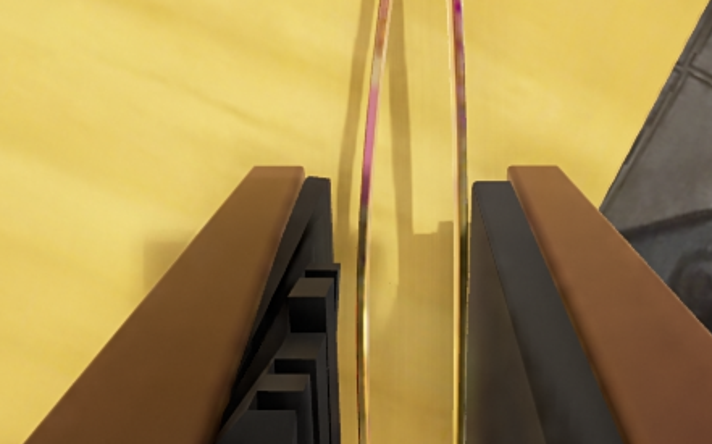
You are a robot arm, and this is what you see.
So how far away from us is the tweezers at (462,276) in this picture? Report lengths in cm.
6 cm
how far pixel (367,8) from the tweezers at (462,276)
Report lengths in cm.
4 cm
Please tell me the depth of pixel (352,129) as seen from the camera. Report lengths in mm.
91 mm
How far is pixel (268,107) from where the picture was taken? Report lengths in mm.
91 mm
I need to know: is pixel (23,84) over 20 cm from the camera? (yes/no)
no
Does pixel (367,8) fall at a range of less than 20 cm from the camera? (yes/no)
yes
